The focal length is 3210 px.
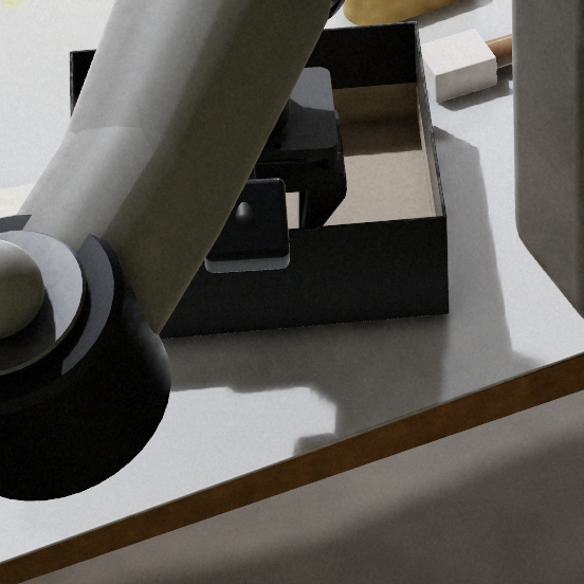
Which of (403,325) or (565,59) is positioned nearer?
(565,59)

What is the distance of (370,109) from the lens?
180.6 centimetres

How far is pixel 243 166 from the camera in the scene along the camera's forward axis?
1191 mm

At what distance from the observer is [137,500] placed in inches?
63.42

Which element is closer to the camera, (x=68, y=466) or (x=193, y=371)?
(x=68, y=466)

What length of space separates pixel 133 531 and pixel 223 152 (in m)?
0.477

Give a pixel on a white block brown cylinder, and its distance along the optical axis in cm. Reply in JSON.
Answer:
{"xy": [446, 59], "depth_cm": 181.9}

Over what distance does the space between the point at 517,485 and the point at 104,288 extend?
151.7 cm

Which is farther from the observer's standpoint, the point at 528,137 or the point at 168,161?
the point at 528,137

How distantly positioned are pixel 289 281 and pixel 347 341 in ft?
0.149

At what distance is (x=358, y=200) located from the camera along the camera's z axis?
1.764 m

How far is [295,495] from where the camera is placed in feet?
8.605

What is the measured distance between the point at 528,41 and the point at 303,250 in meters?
0.319

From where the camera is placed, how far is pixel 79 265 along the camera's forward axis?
1134 millimetres

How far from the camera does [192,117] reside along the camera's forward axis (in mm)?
1172

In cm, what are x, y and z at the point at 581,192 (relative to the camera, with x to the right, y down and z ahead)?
(12.3, -4.3, 137.0)

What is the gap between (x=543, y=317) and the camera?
5.545 feet

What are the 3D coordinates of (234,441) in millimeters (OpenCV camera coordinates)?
(-29, 76, 1637)
